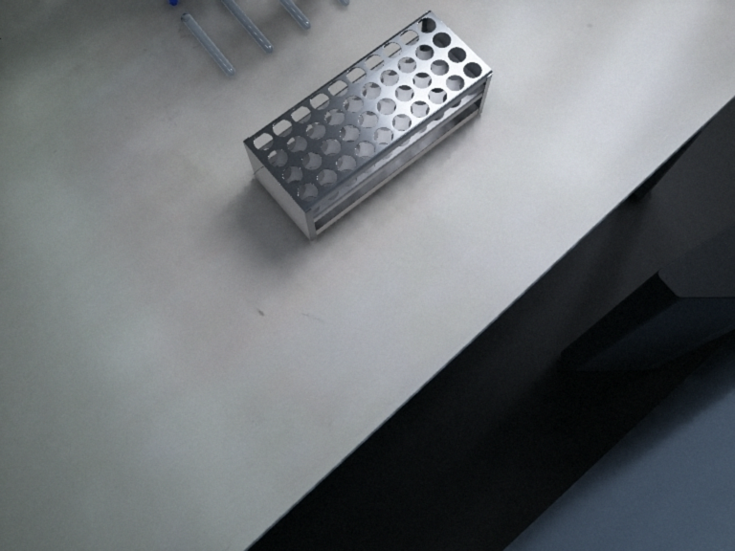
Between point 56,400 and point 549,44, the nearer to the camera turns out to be point 56,400.
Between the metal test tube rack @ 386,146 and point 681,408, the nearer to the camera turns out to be the metal test tube rack @ 386,146.
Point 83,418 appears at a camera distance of 76.1 centimetres.
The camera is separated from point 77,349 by 78.5 centimetres.
